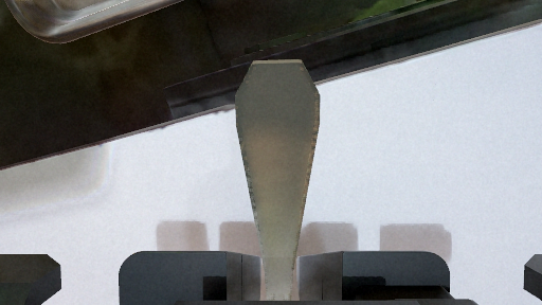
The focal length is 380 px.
what is distance of the metal spatula at 282,125 to the camera
In mm, please.
The depth is 83 mm.

Need the farther of pixel 274,117 and pixel 329,114 from the camera.
Pixel 329,114 lies farther out.

Along the viewing direction, how far away is pixel 341,6? In mm, please.
1025 mm, roughly.

Compute the depth of pixel 174,114 in camera coordinates. In mm, please.
Approximately 450 mm.

dist the metal spatula at 282,125 to pixel 435,235? In mm, please.
Estimated: 191 mm.

Can you tell me which is farther away, pixel 162,31 or pixel 237,239?
Pixel 162,31 is further away.

